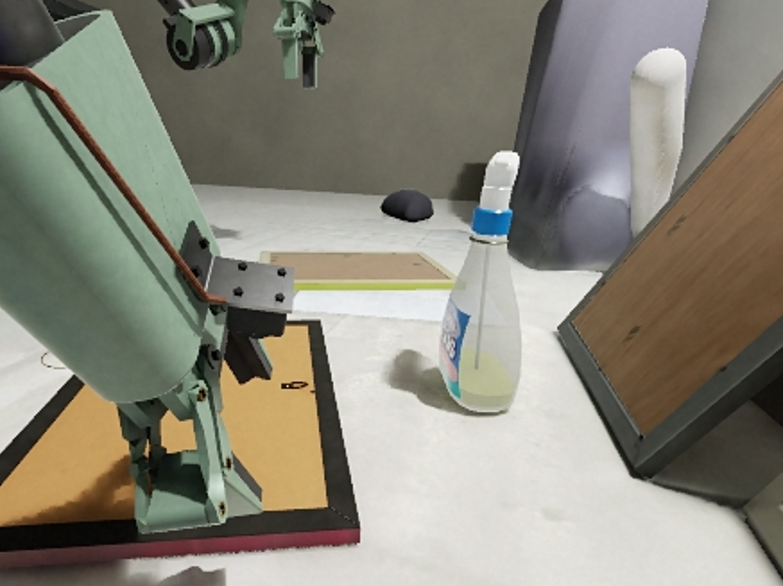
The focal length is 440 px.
The span of the spray bottle seen at x=479, y=300 from edge to edge is 7 centimetres.
Weighing the spray bottle seen at x=479, y=300 against the white sheet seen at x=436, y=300 for camera distance, the nearer is the spray bottle.
The maximum extent of the spray bottle seen at x=479, y=300 is roughly 16 centimetres.
